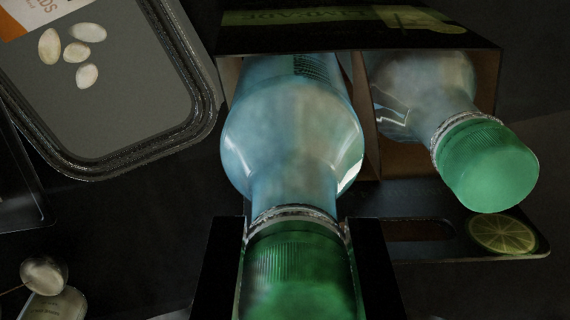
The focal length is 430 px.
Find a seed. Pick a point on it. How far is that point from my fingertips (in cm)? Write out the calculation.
Where the fingertips would meet: at (294, 246), depth ≈ 10.3 cm
Seed: at (70, 53), depth ≈ 25.7 cm
Forward = object depth - fingertip depth = 25.7 - 10.3 = 15.4 cm
Right of the fingertips ≈ -13.2 cm
Down from the fingertips ≈ -8.5 cm
Total distance = √(forward² + right² + down²) = √(15.4² + (-13.2)² + (-8.5)²) = 22.0 cm
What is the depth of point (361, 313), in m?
0.078
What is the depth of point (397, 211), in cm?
16.5
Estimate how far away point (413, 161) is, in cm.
19.7
